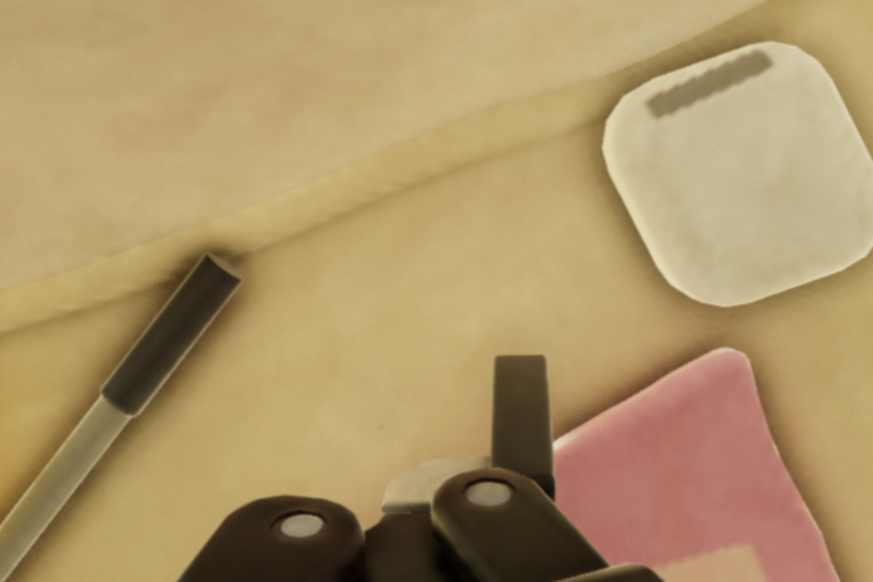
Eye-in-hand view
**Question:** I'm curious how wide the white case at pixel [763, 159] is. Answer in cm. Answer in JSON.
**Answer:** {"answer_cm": 3.8}

